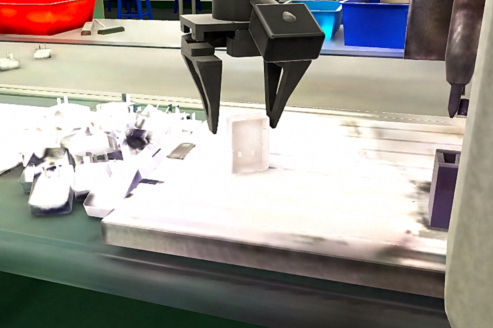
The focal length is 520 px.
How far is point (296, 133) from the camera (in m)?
0.590
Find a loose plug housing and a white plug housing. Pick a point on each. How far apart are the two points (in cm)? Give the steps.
Loose plug housing: at (97, 128), depth ≈ 62.1 cm
White plug housing: at (244, 128), depth ≈ 48.8 cm
Gap in the image plane ≈ 16.6 cm
Depth gap = 62.1 - 48.8 = 13.3 cm
Straight-line distance = √(gap in the image plane² + depth gap²) = √(16.6² + 13.3²) = 21.3 cm
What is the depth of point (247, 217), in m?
0.411
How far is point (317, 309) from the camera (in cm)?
36.6
